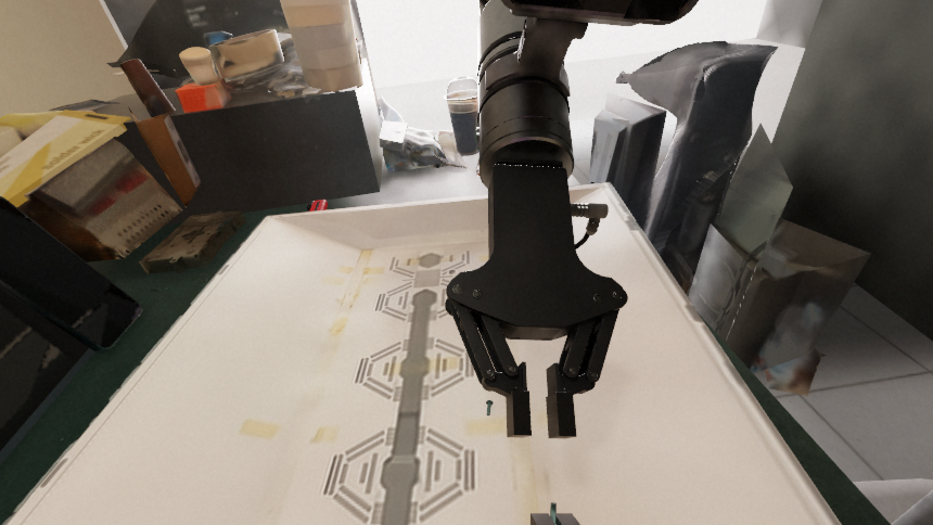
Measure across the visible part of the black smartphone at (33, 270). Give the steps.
Real span: about 7.3 cm
Opposite edges: (14, 298), (55, 238)
Span in pixels = sqrt((55 - 14)^2 + (298 - 238)^2) = 73 px
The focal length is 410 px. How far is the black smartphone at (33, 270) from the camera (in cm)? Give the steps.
Depth = focal length * real span / span in pixels = 410 * 7.3 / 73 = 41.0 cm
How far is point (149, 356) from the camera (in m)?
0.311
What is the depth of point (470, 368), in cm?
30.6
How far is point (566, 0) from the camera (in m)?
0.179
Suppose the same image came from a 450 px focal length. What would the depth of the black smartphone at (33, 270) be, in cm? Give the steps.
Depth = focal length * real span / span in pixels = 450 * 7.3 / 73 = 45.0 cm
